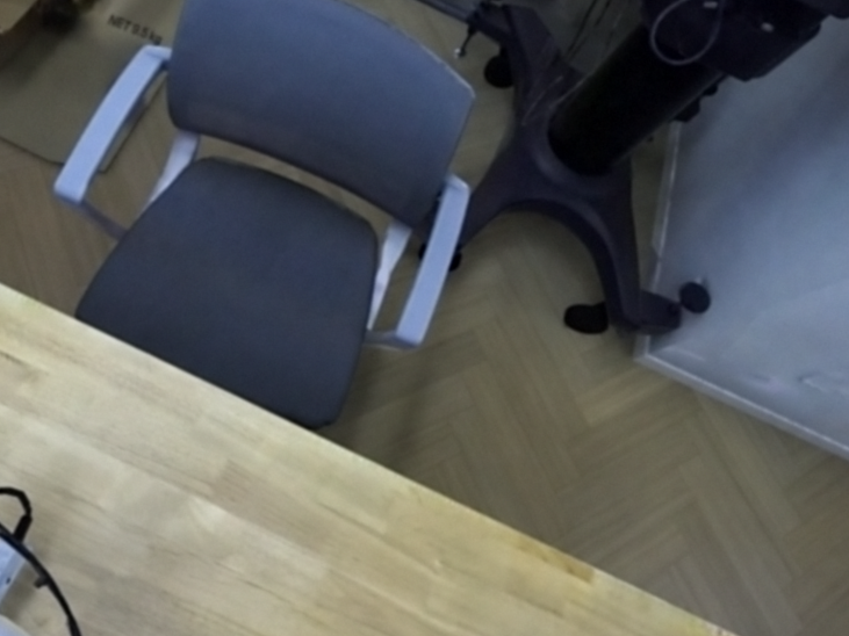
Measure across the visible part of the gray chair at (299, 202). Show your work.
True span ≈ 58.8 cm
Edges: (99, 106), (447, 273)
Apparent span = √((447 − 99)² + (273 − 106)²) = 386 px
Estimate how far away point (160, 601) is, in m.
0.616
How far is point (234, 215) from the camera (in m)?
1.076
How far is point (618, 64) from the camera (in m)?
1.297
